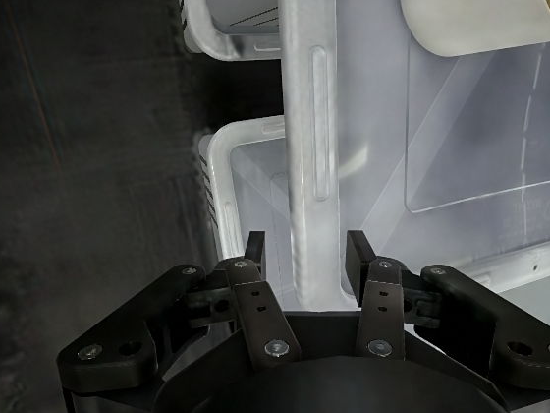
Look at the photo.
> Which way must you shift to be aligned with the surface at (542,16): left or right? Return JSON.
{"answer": "right"}
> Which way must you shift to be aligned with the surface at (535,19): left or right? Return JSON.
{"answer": "right"}
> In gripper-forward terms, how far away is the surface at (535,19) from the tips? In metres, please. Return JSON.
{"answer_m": 0.020}
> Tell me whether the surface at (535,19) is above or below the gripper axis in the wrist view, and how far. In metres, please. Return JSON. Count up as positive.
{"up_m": 0.109}
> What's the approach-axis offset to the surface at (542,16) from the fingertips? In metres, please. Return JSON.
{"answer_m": 0.016}
